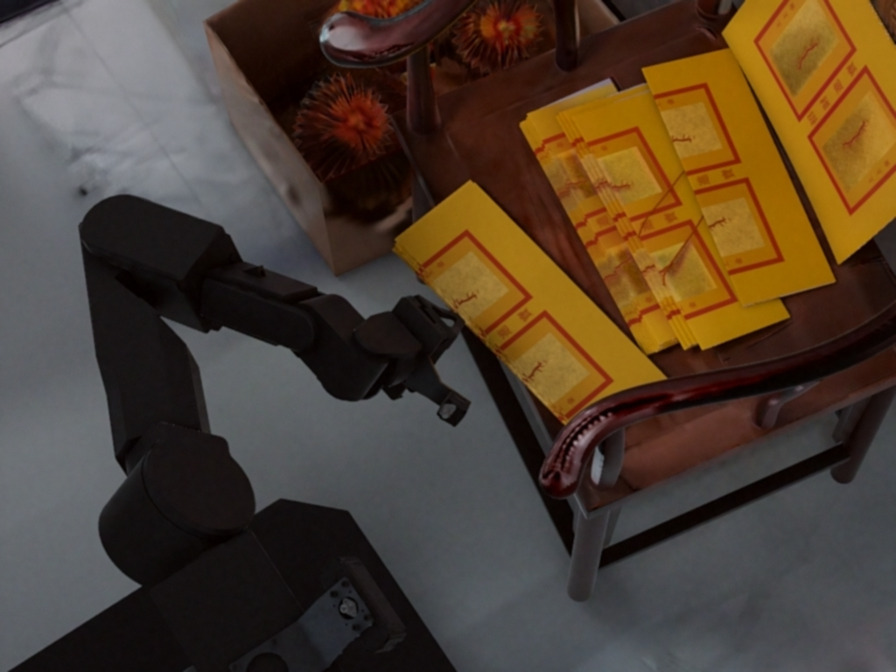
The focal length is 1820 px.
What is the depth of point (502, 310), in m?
2.105
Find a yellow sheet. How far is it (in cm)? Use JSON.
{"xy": [471, 262], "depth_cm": 212.9}
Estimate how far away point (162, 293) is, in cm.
194.8
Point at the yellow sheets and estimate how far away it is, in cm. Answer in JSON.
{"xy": [708, 317], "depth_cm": 209.4}
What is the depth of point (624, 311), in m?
2.120
